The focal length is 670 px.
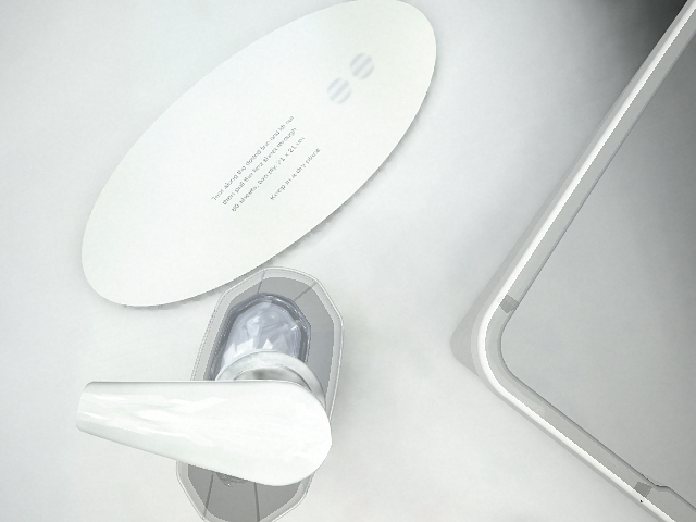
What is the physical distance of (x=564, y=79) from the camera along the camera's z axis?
0.327m

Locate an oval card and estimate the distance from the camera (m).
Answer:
(161,210), 0.286 m

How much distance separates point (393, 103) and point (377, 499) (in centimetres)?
17.5

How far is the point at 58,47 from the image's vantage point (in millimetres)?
290

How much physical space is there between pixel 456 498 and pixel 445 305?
8.5cm

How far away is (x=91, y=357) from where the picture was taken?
277mm

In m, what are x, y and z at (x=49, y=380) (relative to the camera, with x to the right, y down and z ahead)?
(-0.122, 0.049, 0.274)

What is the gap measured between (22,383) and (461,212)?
202 mm

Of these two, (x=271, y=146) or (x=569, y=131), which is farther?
(x=569, y=131)

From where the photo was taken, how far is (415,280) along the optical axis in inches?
11.93

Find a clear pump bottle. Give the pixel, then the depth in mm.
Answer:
[256,458], 114 mm

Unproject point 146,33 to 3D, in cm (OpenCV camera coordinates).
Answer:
(-8.9, -10.1, 29.7)

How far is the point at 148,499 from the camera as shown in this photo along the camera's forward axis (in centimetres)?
27.4

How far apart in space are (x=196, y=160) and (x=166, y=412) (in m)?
0.196

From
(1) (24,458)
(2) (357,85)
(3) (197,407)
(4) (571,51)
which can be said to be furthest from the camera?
(4) (571,51)

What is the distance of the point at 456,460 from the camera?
29.6cm

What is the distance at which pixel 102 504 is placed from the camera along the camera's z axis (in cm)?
27.1

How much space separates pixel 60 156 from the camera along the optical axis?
28.5cm
